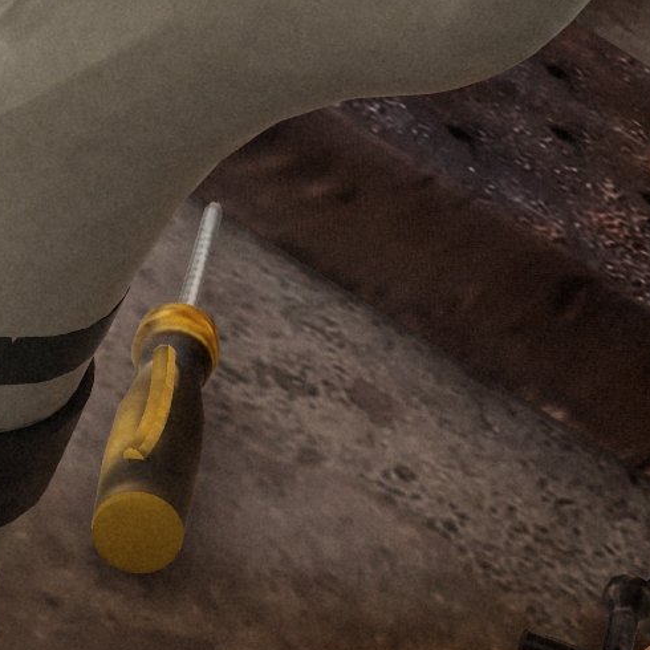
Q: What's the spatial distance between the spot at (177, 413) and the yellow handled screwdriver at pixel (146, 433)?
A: 2cm or so.
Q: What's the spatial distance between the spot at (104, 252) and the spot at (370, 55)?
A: 11cm or so.
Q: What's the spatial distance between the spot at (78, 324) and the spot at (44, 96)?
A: 9cm or so.
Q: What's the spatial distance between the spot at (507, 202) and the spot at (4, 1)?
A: 48cm or so.
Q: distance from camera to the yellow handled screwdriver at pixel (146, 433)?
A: I'd say 168cm.
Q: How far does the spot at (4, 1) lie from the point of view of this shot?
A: It's roughly 137cm from the lens.
